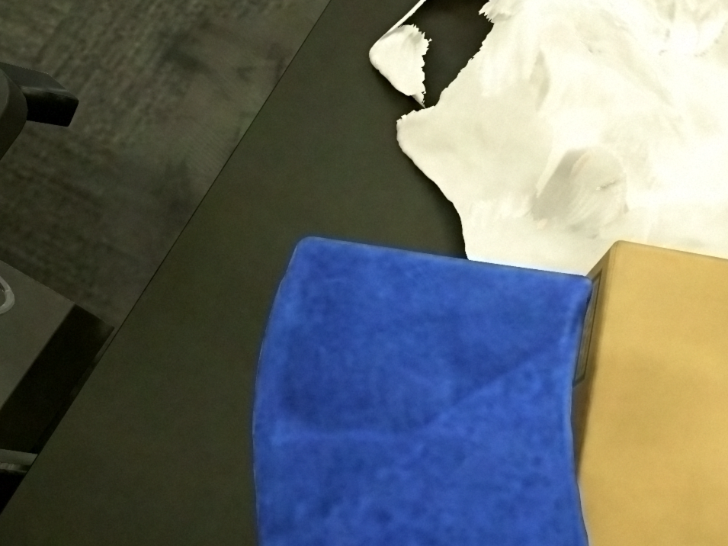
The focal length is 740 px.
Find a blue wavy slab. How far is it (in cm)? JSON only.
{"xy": [420, 501], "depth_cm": 14.6}
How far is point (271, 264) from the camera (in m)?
0.502
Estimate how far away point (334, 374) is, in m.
0.153
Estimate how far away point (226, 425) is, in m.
0.475
